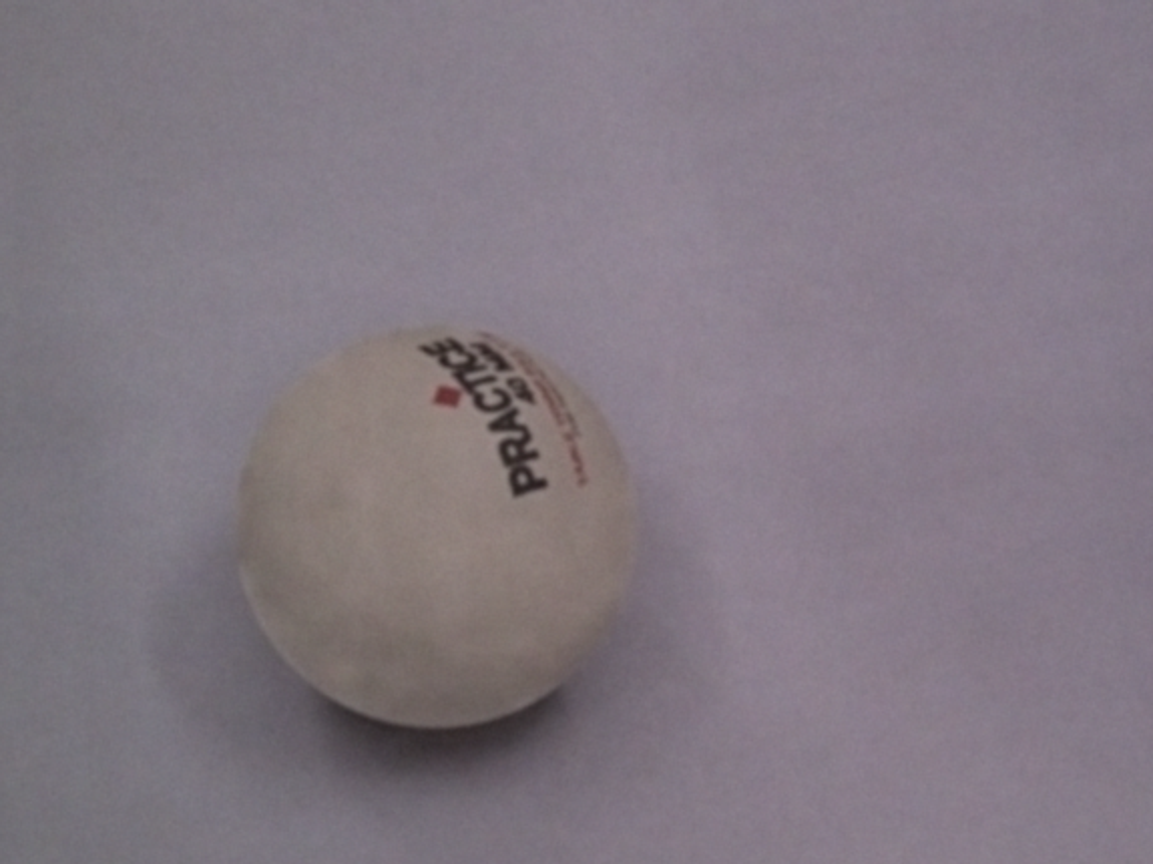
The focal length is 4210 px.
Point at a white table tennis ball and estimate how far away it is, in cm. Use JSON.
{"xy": [412, 585], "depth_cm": 40.1}
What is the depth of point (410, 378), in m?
0.406
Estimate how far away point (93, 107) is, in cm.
49.8
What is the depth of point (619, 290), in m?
0.479
